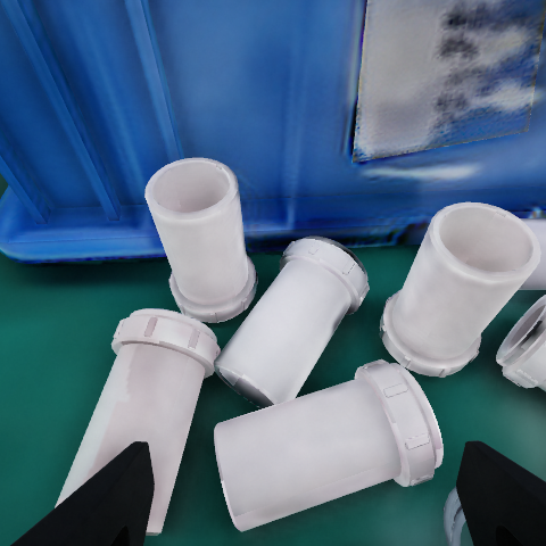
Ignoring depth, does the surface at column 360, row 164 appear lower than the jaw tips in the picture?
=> No.
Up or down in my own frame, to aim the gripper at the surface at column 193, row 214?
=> Up.
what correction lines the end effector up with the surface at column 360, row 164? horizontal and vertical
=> 2.3 centimetres right and 5.4 centimetres up.
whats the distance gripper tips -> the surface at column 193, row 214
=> 6.3 centimetres.
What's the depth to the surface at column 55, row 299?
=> 14.4 centimetres.
